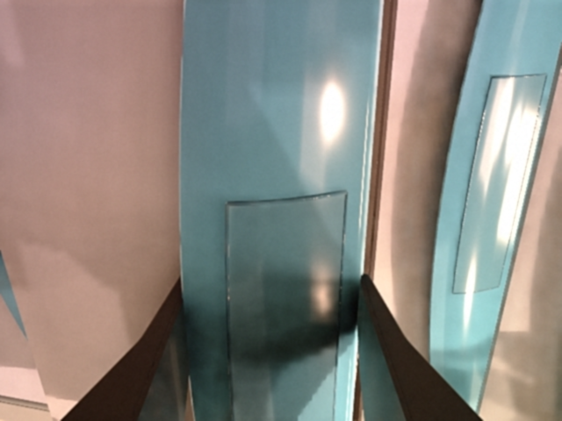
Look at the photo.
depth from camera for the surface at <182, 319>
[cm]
13.1cm

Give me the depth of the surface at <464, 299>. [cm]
29.4cm

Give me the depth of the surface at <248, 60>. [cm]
10.4cm

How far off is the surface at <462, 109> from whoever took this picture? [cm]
24.3cm

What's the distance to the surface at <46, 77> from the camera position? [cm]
13.4cm

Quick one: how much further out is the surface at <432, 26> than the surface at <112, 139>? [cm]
10.8cm

